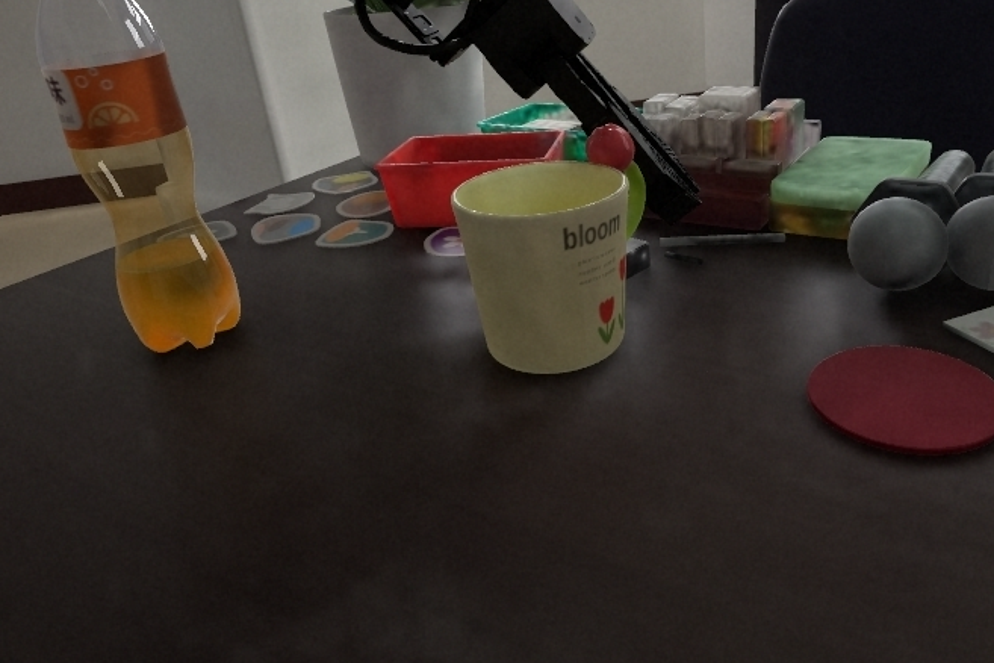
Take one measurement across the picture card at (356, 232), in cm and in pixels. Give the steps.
Actual size: about 6.2 cm
Edges: (320, 235), (393, 230)
Size in the image = sqrt((393 - 320)^2 + (235 - 230)^2) = 73 px
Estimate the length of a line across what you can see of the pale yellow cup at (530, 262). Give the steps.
Actual size: about 8.8 cm
Edges: (470, 278), (630, 237)
Size in the image = sqrt((630 - 470)^2 + (278 - 237)^2) = 165 px
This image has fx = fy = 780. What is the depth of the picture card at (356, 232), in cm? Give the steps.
Distance = focal length * actual size / size in the image = 780 * 6.2 / 73 = 66.2 cm
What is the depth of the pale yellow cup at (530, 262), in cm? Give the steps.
Distance = focal length * actual size / size in the image = 780 * 8.8 / 165 = 41.6 cm
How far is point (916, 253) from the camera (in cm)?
43.9
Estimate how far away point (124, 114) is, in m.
0.418
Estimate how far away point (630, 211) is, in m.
0.472
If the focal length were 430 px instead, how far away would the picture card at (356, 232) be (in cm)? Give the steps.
Distance = focal length * actual size / size in the image = 430 * 6.2 / 73 = 36.5 cm
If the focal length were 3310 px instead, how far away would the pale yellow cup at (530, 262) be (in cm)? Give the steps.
Distance = focal length * actual size / size in the image = 3310 * 8.8 / 165 = 176.5 cm
